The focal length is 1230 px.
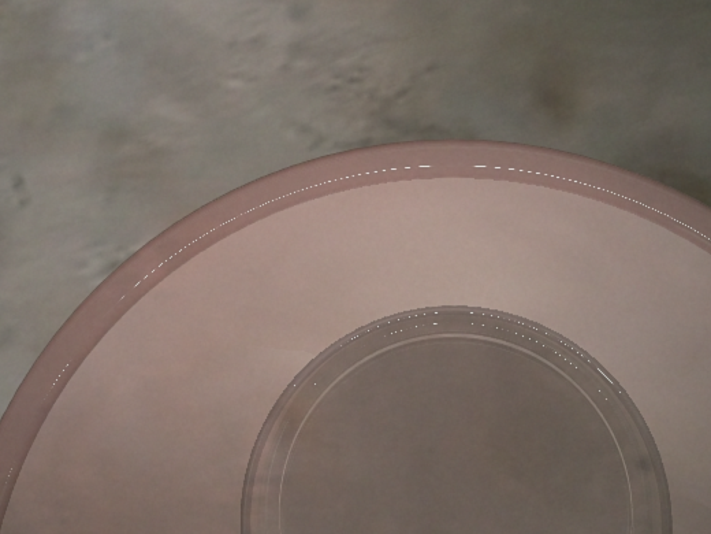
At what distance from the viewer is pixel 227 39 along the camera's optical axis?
0.173m

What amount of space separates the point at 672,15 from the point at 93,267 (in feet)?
0.286

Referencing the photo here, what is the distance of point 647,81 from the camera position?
0.549 ft

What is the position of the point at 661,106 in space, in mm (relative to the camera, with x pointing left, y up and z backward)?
(-42, 22, -167)

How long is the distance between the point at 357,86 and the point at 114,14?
0.036m

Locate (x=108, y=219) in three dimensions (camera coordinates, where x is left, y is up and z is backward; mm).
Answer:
(34, 7, -172)

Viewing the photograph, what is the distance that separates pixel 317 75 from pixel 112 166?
31mm

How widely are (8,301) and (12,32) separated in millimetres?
38

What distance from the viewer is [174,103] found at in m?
0.173

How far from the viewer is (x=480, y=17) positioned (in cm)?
17.0

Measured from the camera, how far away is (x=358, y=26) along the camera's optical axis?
0.171 m

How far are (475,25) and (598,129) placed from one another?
22 millimetres

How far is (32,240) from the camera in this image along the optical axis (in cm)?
17.3

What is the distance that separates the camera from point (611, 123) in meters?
0.167

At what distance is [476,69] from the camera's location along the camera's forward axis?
0.169 meters

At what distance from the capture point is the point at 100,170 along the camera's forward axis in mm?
173

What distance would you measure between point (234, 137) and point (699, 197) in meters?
0.064

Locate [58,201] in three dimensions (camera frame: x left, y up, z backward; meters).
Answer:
(0.042, 0.009, -0.173)
